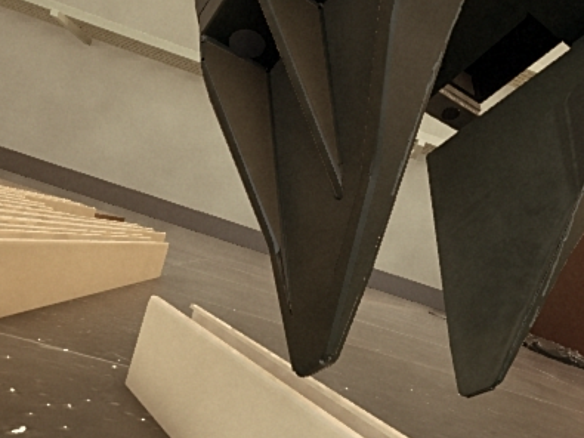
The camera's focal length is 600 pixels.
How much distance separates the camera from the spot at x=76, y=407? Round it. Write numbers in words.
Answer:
Twenty centimetres.
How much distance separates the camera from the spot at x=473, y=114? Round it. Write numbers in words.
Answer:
Eighteen centimetres.
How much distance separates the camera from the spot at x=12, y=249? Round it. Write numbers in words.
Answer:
Twenty-nine centimetres.
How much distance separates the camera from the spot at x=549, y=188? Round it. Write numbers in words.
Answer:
Fourteen centimetres.
